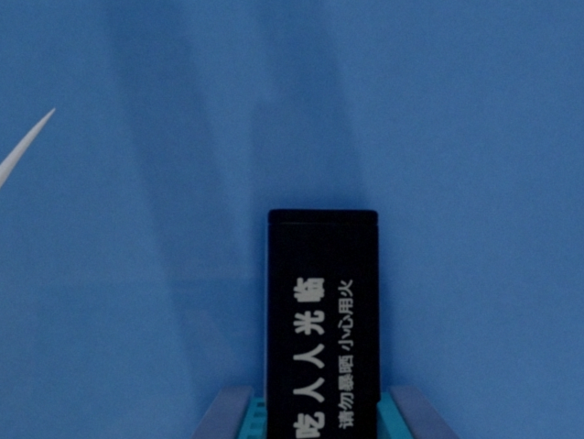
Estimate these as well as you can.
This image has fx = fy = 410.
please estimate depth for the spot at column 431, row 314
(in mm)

85 millimetres.

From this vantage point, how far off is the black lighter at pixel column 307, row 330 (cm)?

6.8 centimetres.

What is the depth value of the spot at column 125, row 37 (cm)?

7.9 centimetres.

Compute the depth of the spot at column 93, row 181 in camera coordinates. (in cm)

7.7 centimetres.

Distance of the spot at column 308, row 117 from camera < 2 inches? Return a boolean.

False

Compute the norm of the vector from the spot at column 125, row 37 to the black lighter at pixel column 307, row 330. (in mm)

65 millimetres.

